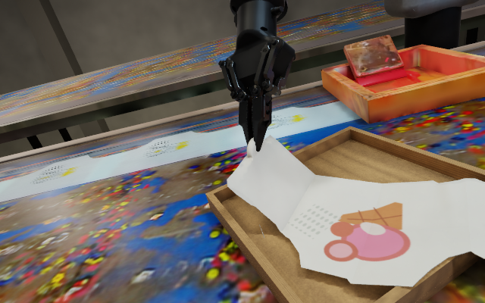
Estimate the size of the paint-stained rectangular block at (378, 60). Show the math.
True size ≈ 10.7 cm
Edge pixels: (350, 67), (399, 55)
Size in pixels = sqrt((399 - 350)^2 + (67 - 55)^2) = 50 px
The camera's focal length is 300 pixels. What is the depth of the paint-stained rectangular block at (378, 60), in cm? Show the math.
Distance from the camera = focal length * true size / size in pixels = 300 * 10.7 / 50 = 64.2 cm
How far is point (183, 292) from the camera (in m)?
0.286
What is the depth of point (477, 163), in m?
0.351
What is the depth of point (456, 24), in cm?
77.1
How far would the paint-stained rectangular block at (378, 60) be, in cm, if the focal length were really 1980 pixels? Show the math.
Distance from the camera = focal length * true size / size in pixels = 1980 * 10.7 / 50 = 423.7 cm
